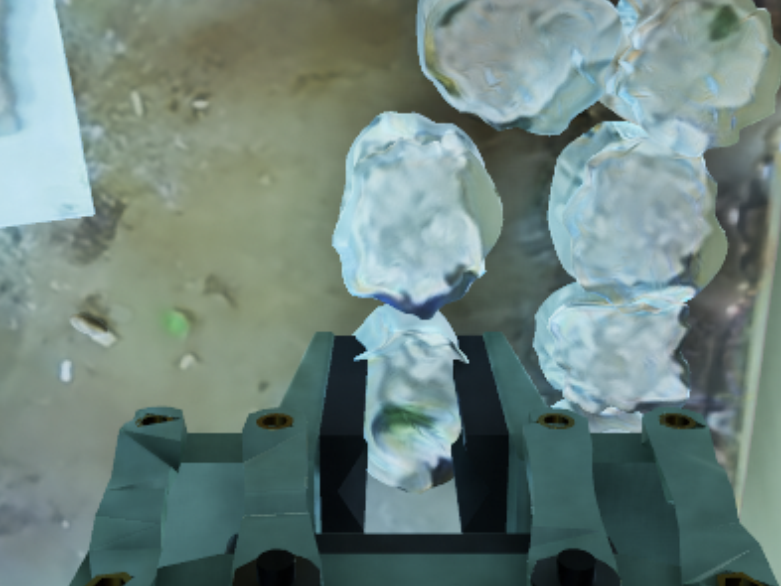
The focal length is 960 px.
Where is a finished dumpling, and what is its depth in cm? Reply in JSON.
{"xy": [527, 62], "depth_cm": 19.0}
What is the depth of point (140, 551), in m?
0.123
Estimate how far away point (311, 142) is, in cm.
21.3
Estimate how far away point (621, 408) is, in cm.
21.3
